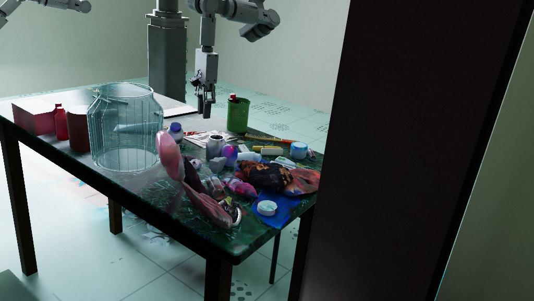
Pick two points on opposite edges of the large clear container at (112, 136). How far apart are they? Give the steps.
True size: about 26.1 cm
Edges: (124, 82), (124, 172)
Size in pixels = 172 - 82 = 90 px
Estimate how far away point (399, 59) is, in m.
0.441
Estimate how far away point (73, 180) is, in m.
2.484
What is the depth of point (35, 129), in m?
1.236
